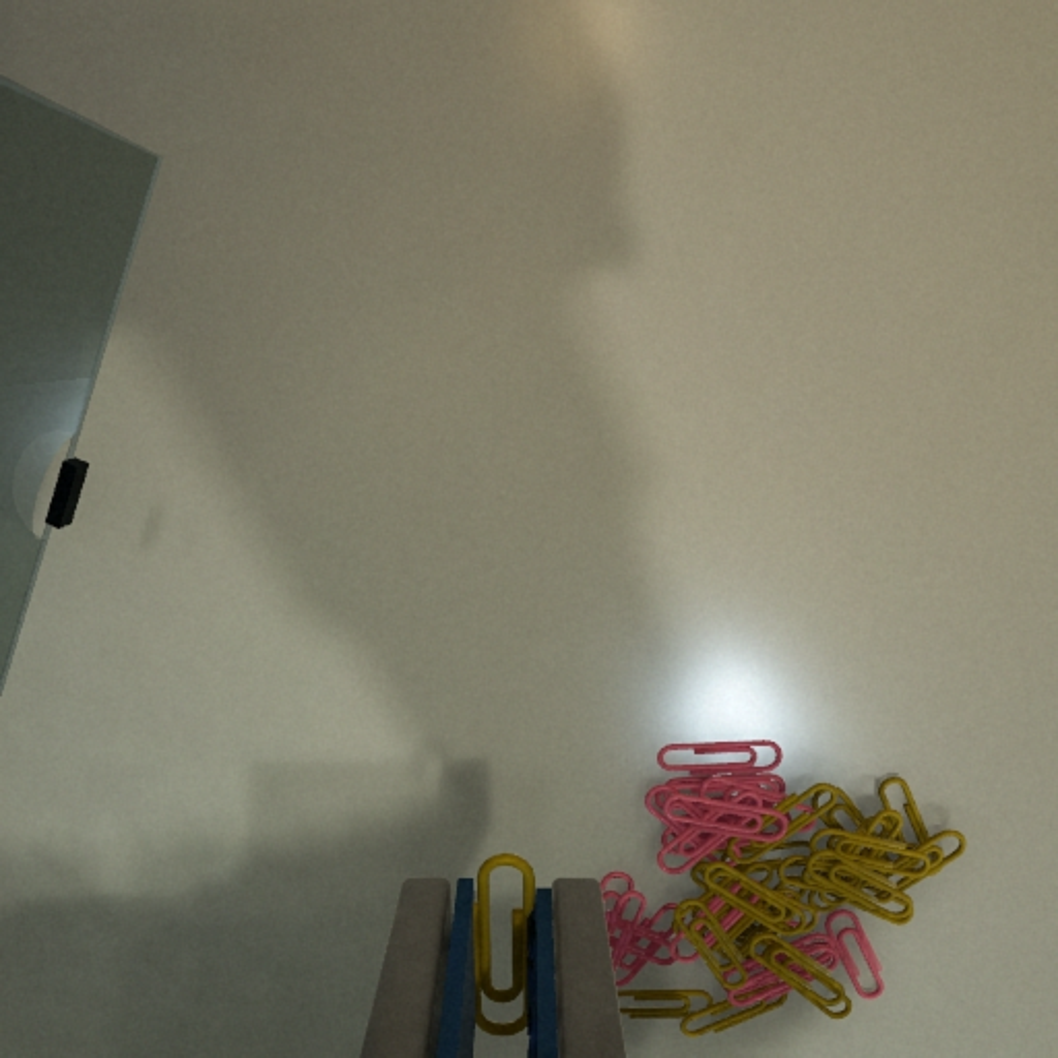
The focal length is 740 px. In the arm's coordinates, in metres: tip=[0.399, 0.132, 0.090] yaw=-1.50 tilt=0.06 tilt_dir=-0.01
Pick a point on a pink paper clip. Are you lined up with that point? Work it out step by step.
Pink paper clip: at (674, 817)
Spot straight below the gripper: (512, 676)
Gap right in the picture ≈ 0.037 m
Gap up in the picture ≈ -0.031 m
Picture right, in the arm's axes = (cos(yaw), sin(yaw)) = (cos(-1.50), sin(-1.50)) = (0.071, -0.997)
Picture up, in the arm's axes = (-sin(yaw), cos(yaw)) = (0.997, 0.071)
Move = gap right × picture right + gap up × picture up = 0.037 × (0.071, -0.997) + (-0.031) × (0.997, 0.071) = (-0.028, -0.039) m
Target = tip + move = (0.399, 0.132) + (-0.028, -0.039) = (0.371, 0.093) m
Length of the move = √((-0.028)² + (-0.039)²) = 0.048 m
Lined up (within 0.02 m)? 0.048 ≥ 0.02, so no
